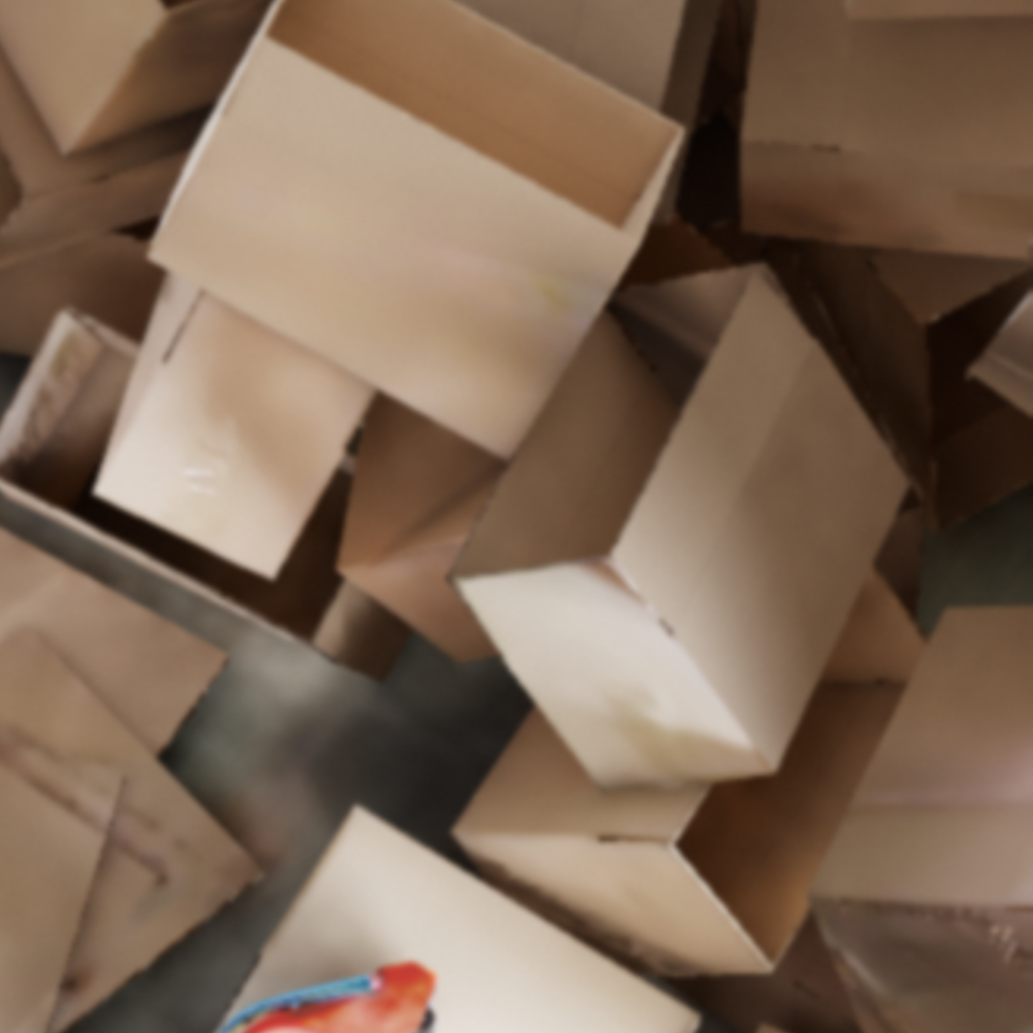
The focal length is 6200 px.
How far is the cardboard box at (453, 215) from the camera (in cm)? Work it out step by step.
Actual size ≈ 25.9 cm
Endpoints: (226, 90), (605, 300)
Apparent size = √((605 - 226)² + (300 - 90)²) = 433 px
Distance = focal length × actual size / apparent size = 6200 × 25.9 / 433 = 370.9 cm
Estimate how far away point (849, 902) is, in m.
3.771
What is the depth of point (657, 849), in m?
3.788
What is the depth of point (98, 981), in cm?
409.9
